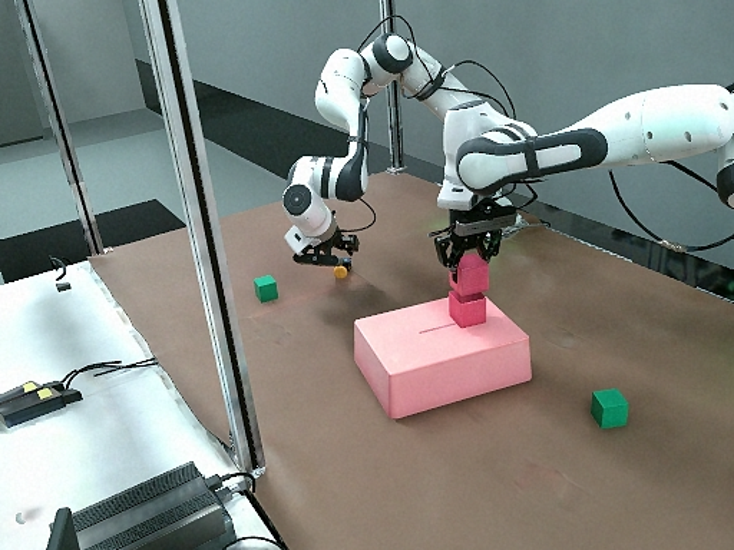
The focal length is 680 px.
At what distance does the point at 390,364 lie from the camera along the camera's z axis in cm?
133.0

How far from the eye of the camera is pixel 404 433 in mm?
1305

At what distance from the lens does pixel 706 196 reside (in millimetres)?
2170

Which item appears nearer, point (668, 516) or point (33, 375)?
point (668, 516)

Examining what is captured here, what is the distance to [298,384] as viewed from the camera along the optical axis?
4.829 feet

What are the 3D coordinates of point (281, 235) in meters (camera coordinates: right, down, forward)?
(-0.276, -0.127, 2.198)

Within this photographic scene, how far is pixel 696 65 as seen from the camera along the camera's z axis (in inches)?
81.14

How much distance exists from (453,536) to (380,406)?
1.170 ft

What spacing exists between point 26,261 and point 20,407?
41.00 inches

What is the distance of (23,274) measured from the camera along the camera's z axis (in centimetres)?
223.4

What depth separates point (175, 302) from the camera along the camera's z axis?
1.85m

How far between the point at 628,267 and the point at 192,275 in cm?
122.2

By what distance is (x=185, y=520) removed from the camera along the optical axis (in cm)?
100.4

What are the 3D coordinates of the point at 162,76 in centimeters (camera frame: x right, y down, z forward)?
(-27.0, -26.2, 89.9)

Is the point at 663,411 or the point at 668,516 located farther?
the point at 663,411

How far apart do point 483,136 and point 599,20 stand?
143.3 centimetres

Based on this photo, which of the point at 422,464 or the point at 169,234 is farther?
the point at 169,234
